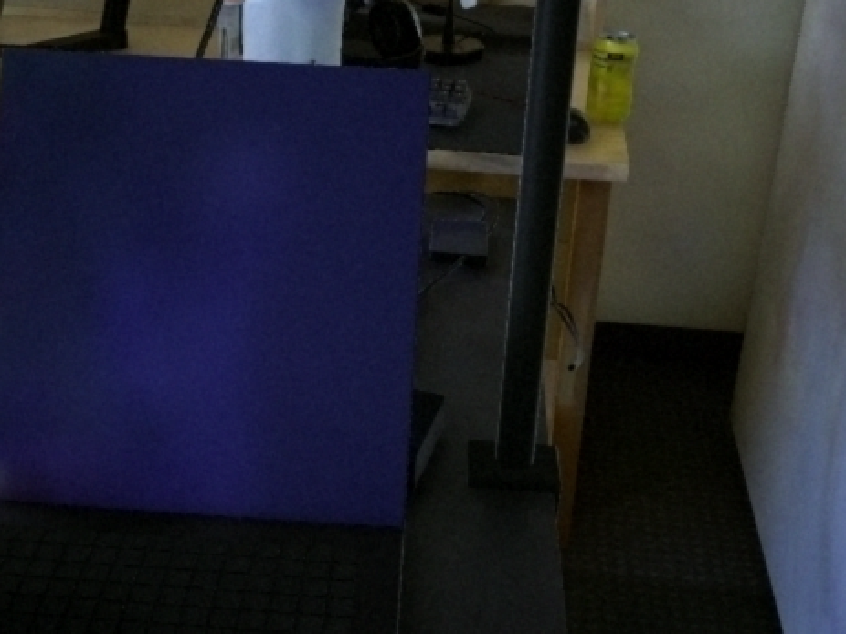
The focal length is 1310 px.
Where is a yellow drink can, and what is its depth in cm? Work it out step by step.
Location: (614, 77)
Opposite edges: (606, 122), (617, 31)
Apparent span = sqrt((617 - 606)^2 + (122 - 31)^2) = 92 px
Physical span ≈ 13.6 cm
Depth = focal length * physical span / apparent span = 1310 * 13.6 / 92 = 193.7 cm
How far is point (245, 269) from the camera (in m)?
1.047
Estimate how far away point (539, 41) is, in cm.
96.6
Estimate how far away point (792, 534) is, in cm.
205.7
